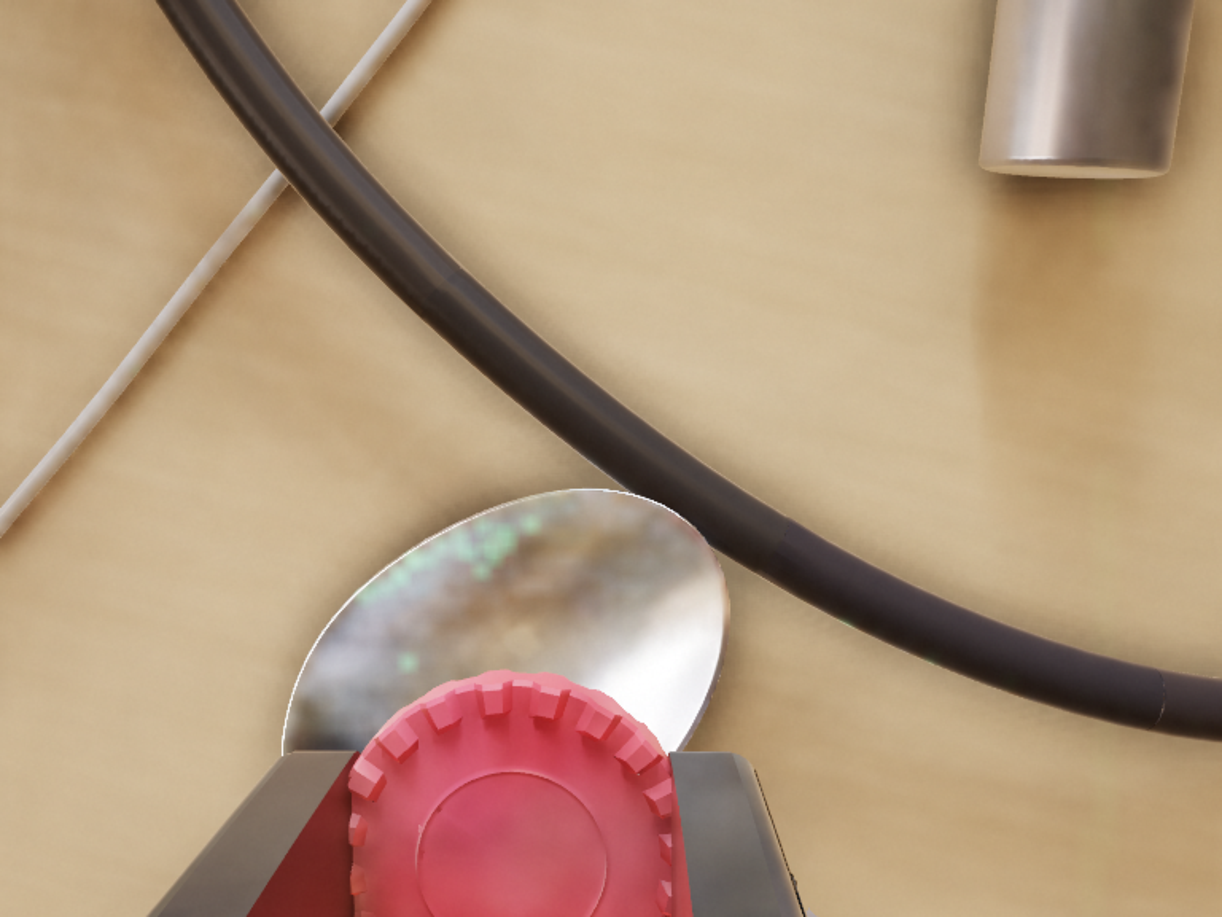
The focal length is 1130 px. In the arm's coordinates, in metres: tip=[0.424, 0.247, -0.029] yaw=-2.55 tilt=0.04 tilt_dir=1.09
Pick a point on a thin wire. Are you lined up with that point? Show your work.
Thin wire: at (261, 199)
Where the gripper would land: (552, 731)
Offset right in the picture ≈ -0.035 m
Offset up in the picture ≈ 0.064 m
Picture right, in the arm's axes = (cos(yaw), sin(yaw)) = (cos(-2.55), sin(-2.55)) = (-0.830, -0.558)
Picture up, in the arm's axes = (-sin(yaw), cos(yaw)) = (0.558, -0.830)
Move = offset right · picture right + offset up · picture up = -0.035 · (-0.830, -0.558) + 0.064 · (0.558, -0.830) = (0.065, -0.034) m
Target = tip + move = (0.424, 0.247) + (0.065, -0.034) = (0.489, 0.213) m
Length of the move = √(0.065² + (-0.034)²) = 0.073 m
Lined up (within 0.02 m)? 0.073 ≥ 0.02, so no
